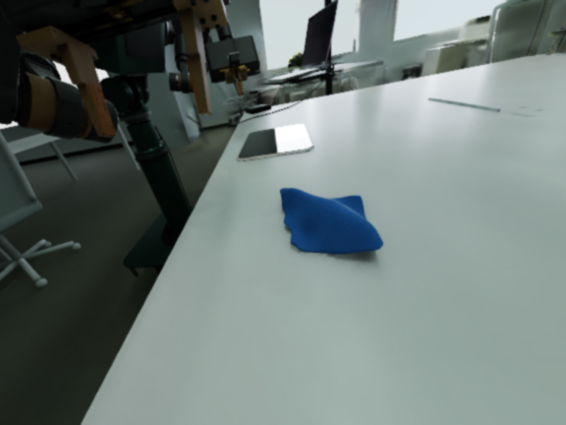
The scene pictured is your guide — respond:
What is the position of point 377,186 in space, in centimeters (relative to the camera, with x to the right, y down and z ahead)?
(11.7, -3.4, 31.3)

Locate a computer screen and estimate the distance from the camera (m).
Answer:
(317, 52), 1.189 m

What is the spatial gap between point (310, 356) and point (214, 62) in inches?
26.66

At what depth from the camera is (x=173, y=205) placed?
95.8 centimetres

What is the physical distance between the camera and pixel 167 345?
148 millimetres

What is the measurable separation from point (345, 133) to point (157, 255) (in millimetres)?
937

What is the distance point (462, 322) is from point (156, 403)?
0.639 ft

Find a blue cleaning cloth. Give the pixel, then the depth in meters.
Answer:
[340,233], 0.207 meters

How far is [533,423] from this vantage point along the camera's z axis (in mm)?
119

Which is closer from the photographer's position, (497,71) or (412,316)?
(412,316)

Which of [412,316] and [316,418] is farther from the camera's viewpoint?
[412,316]

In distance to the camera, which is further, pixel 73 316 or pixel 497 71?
pixel 73 316

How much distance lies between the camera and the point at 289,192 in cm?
27.3

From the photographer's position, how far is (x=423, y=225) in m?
0.239

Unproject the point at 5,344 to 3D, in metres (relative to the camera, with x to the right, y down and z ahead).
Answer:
(-1.383, 0.657, 0.869)

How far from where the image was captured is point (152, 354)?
0.469ft

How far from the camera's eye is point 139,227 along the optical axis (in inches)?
64.69

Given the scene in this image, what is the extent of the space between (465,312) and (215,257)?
19.8 cm

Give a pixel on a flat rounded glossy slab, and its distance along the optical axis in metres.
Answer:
(273, 147), 0.497 metres

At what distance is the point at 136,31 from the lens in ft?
2.005
